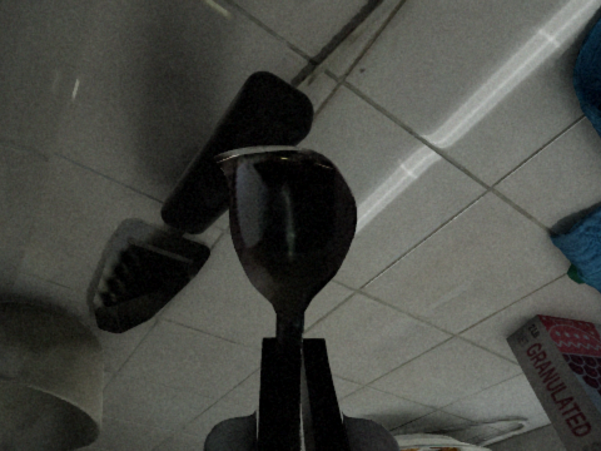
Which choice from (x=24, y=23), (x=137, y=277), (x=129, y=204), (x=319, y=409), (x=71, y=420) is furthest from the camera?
(x=71, y=420)

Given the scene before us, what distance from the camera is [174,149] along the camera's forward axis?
7.23 inches

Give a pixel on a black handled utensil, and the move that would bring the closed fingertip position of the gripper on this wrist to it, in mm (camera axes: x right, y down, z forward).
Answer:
(278, 114), offset (-5, -79, 5)

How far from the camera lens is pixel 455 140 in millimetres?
194

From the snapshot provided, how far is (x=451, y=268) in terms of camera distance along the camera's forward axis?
0.26 meters

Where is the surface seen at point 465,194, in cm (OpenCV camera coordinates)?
(9.4, -1.8, 21.8)

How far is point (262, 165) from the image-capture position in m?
0.10

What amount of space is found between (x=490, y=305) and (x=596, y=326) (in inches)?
3.82

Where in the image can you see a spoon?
[273, 198]

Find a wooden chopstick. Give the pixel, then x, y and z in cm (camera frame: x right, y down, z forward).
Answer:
(304,84), at (0.1, -6.4, 16.4)

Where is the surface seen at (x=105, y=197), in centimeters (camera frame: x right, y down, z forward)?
(-11.3, -1.6, 20.0)

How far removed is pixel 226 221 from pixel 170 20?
0.11 meters

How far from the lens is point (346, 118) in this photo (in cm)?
18.0

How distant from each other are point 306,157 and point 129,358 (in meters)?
0.31

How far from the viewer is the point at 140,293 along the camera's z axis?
24.9 centimetres

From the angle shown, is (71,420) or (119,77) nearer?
(119,77)

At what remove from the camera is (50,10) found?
13.8cm

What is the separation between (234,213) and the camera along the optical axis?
94 millimetres

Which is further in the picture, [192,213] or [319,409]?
[192,213]

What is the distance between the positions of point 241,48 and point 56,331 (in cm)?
23.1
